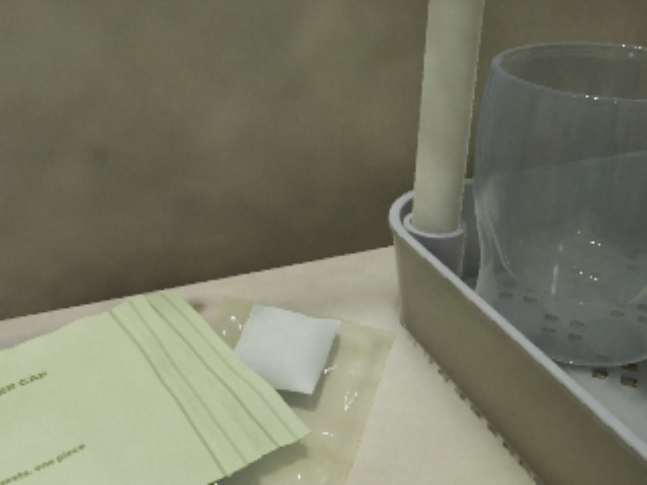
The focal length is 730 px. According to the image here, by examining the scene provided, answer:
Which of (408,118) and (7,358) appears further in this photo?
(408,118)

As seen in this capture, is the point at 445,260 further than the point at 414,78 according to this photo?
No

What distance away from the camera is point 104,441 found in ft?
0.576

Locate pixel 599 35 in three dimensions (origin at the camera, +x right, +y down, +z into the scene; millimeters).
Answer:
(109, -82, 293)

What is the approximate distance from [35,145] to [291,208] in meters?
0.093

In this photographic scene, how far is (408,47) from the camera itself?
0.261 metres

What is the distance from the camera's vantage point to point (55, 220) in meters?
0.238

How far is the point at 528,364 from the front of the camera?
0.178 m

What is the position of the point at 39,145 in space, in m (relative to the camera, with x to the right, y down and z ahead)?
(-0.090, -0.031, 0.225)

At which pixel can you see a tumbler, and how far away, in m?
(562, 214), 0.202 m

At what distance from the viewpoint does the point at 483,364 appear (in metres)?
0.199

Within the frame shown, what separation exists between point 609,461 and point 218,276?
154mm

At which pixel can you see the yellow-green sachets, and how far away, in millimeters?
[90, 459], 172 millimeters

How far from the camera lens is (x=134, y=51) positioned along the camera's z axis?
0.734 feet

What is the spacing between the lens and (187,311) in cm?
22.5

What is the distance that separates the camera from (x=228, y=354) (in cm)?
21.3

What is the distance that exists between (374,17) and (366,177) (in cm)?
6.0

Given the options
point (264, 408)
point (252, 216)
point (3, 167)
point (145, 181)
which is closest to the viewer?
point (264, 408)

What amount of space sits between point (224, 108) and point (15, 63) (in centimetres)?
6.8
